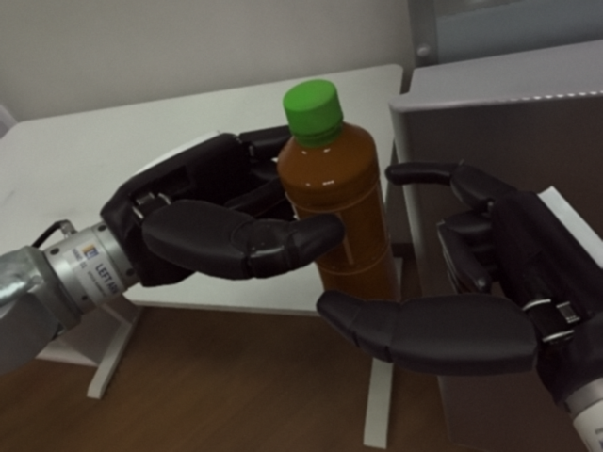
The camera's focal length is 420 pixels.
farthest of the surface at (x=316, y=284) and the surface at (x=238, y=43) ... surface at (x=238, y=43)
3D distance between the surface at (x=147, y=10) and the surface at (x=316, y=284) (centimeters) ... 76.8
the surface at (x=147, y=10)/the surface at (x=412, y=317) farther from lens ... surface at (x=147, y=10)
